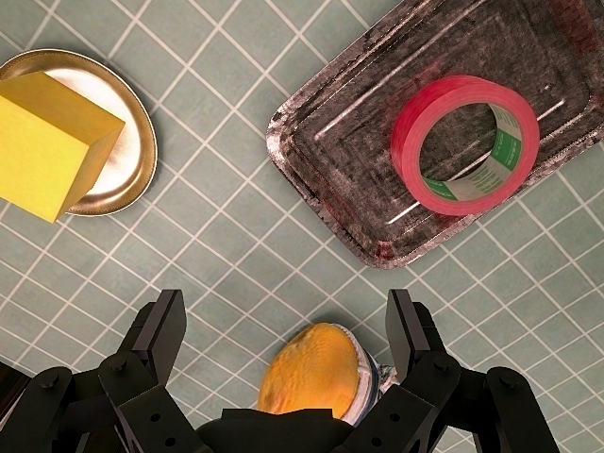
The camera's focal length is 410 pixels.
In this photo, of the dish at column 129, row 164 and the yellow cube at column 47, row 170, the more distant one is the dish.
The image puts the red tape at column 518, row 150 at a depth of 31 cm.
Between pixel column 160, row 336 and pixel column 59, row 146, the one that lies farther from the camera is pixel column 59, row 146.
In camera coordinates, pixel column 25, row 98 has a depth of 28 cm.
